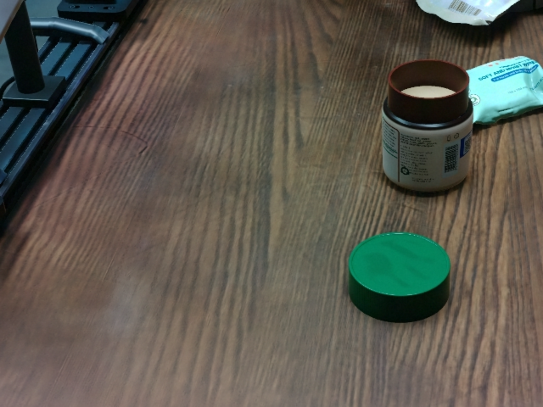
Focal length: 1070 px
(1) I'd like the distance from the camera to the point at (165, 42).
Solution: approx. 103.1 cm
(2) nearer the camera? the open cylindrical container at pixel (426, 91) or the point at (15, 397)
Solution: the point at (15, 397)
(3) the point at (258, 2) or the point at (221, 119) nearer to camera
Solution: the point at (221, 119)
